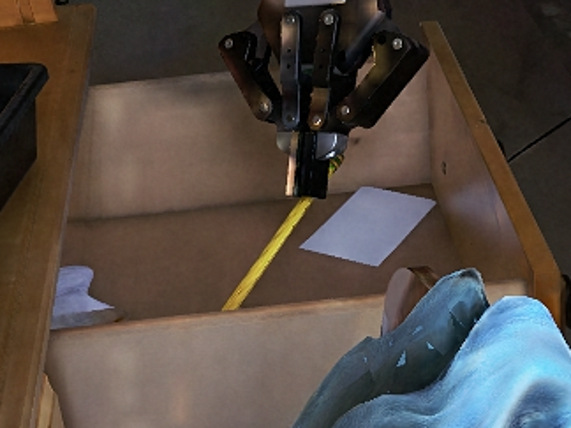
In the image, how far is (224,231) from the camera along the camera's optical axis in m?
0.957

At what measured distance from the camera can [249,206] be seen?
3.238 ft

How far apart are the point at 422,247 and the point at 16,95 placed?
0.342 metres

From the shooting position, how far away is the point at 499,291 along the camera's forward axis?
659 mm

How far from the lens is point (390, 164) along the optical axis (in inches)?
38.78

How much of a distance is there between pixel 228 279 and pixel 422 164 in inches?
7.27

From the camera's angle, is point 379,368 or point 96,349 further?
point 96,349

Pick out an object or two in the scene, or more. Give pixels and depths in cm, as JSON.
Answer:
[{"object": "white card", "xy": [390, 215], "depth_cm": 94.6}, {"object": "yellow pencil", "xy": [304, 205], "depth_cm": 77.1}]

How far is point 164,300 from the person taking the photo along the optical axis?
34.65 inches

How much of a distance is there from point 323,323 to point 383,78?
0.157 meters

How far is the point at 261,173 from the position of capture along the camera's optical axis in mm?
982

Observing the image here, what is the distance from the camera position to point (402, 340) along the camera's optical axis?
46.0 cm

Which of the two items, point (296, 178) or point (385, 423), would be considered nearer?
point (385, 423)

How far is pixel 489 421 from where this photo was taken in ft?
1.276

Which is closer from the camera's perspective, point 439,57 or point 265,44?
point 265,44

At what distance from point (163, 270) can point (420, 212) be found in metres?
0.187

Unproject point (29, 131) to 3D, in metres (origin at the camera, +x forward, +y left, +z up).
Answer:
(0.699, 0.134, 0.043)

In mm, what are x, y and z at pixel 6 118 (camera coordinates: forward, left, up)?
(644, 135, 46)
